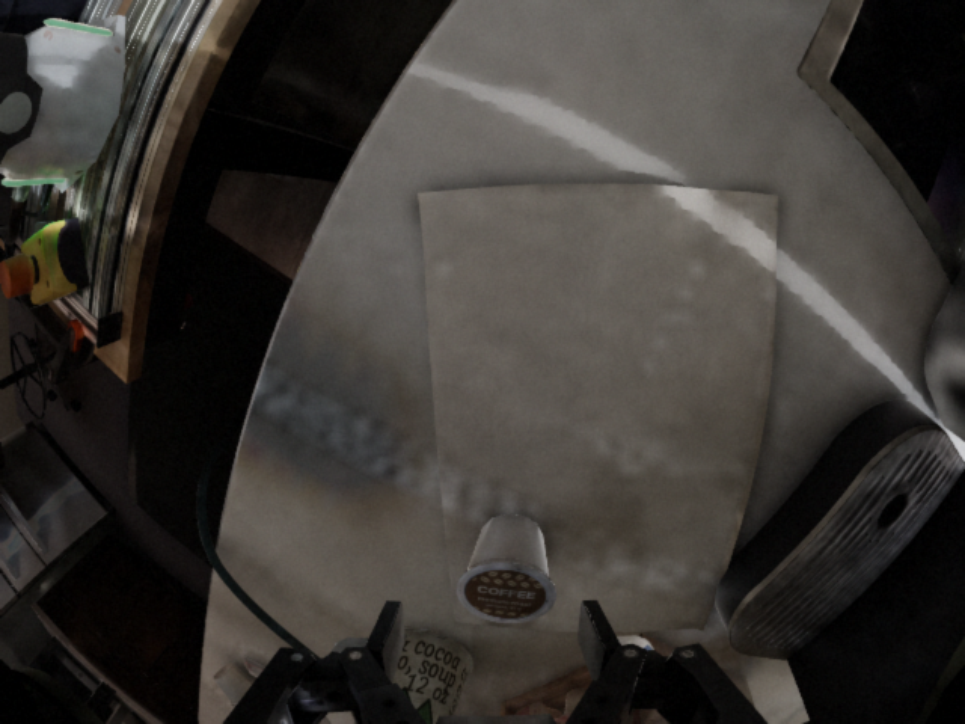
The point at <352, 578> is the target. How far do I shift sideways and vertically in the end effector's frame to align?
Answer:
9.7cm left / 4.1cm down
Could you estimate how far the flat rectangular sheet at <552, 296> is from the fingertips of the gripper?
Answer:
about 14.2cm
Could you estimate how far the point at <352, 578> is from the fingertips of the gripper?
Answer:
about 14.9cm
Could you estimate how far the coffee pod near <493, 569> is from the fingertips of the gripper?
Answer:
about 2.4cm
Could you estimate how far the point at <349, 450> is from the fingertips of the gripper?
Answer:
about 11.8cm
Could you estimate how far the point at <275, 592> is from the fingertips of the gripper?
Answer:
about 23.7cm
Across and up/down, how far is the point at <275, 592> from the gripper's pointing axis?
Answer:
17.9cm left / 8.0cm down
